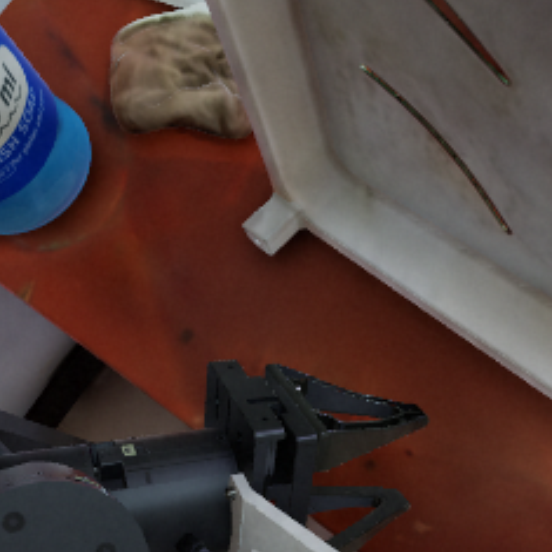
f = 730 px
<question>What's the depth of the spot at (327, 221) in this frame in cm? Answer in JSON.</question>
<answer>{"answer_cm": 51.7}</answer>
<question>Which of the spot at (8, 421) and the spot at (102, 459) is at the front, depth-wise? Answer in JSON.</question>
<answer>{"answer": "spot at (102, 459)"}</answer>
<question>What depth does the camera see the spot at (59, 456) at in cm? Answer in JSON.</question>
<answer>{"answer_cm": 28.8}</answer>
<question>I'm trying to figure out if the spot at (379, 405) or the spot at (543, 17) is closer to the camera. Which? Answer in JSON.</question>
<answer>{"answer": "spot at (543, 17)"}</answer>
